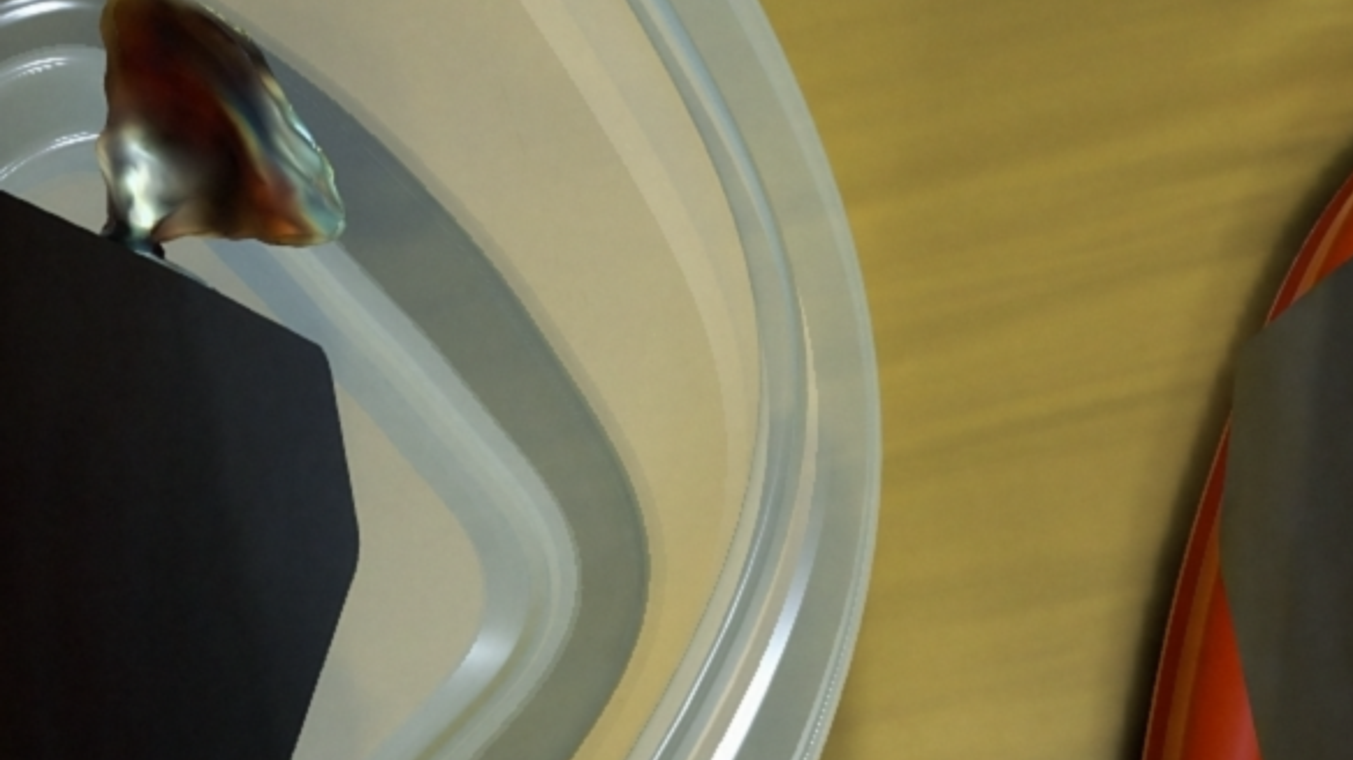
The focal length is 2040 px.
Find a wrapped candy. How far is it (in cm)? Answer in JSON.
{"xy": [211, 119], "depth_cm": 15.3}
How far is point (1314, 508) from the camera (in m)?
0.073
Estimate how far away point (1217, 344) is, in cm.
16.8
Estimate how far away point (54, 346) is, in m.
0.061
